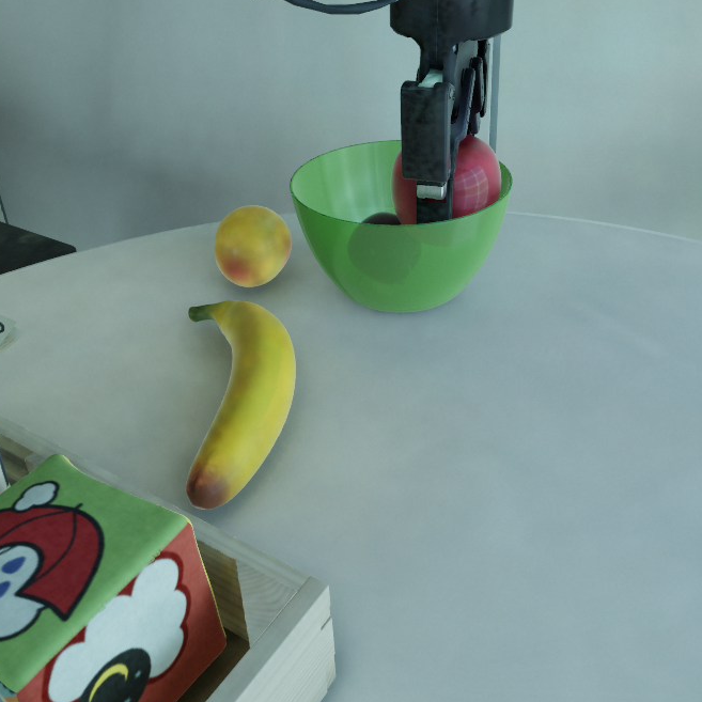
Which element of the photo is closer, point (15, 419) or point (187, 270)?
point (15, 419)

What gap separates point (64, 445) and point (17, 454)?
7.6 centimetres

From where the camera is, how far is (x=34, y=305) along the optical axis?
1.938 ft

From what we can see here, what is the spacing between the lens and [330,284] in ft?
1.953

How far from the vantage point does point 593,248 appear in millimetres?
624

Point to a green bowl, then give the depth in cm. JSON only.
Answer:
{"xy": [353, 174], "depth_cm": 60.3}

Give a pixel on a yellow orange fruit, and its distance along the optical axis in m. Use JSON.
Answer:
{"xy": [249, 243], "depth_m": 0.560}

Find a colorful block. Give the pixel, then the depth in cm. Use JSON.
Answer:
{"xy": [76, 635], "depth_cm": 25.6}

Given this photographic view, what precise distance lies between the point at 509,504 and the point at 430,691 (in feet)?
0.357

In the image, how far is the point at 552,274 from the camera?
23.36 inches

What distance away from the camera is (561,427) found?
1.479 ft

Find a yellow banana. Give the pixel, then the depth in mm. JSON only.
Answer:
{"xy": [248, 404], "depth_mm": 420}

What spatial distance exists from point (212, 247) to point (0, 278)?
16.6 centimetres

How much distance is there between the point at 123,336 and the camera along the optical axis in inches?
21.66

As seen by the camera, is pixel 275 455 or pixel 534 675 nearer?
pixel 534 675

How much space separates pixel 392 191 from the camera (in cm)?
52.8

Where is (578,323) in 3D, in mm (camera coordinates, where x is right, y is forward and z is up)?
(154, 537, 19)

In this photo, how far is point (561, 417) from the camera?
45.8cm

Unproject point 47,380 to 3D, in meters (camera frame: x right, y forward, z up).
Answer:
(-0.192, 0.511, -0.018)

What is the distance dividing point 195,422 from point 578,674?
0.246m

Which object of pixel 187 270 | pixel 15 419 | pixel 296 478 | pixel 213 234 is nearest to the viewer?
pixel 296 478
